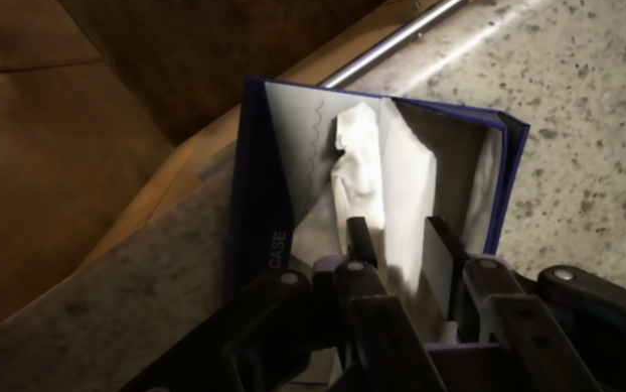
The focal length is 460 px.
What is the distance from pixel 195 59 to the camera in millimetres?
1029

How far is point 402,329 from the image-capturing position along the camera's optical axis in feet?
0.306

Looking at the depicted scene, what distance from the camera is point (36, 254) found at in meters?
0.416

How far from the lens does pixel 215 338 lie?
0.099 m

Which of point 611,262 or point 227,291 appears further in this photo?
point 611,262

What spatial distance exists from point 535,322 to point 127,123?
0.812 meters

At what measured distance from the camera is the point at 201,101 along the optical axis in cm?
105.9

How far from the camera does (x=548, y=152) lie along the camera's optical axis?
240mm

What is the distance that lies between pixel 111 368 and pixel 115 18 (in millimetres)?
925

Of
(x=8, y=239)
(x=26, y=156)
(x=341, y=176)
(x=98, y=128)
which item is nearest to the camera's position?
(x=341, y=176)

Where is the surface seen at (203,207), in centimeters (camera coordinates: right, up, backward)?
(-5.5, -0.6, -23.4)

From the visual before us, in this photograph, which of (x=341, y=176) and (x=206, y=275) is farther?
(x=206, y=275)

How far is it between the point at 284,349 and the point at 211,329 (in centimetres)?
3.0

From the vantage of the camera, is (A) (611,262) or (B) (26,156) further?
(B) (26,156)

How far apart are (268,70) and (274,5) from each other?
0.449 feet

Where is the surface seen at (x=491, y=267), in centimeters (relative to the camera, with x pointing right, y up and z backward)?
(4.8, -1.9, -12.6)

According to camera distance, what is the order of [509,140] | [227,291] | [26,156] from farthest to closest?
[26,156]
[227,291]
[509,140]

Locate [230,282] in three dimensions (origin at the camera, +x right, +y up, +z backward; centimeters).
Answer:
(-4.2, -4.4, -23.7)

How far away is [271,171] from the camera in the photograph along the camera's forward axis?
22.2cm

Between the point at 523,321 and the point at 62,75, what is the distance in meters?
0.749

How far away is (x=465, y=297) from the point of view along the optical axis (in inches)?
5.16

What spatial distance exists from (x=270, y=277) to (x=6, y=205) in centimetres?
39.7

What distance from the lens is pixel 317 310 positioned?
4.81 inches
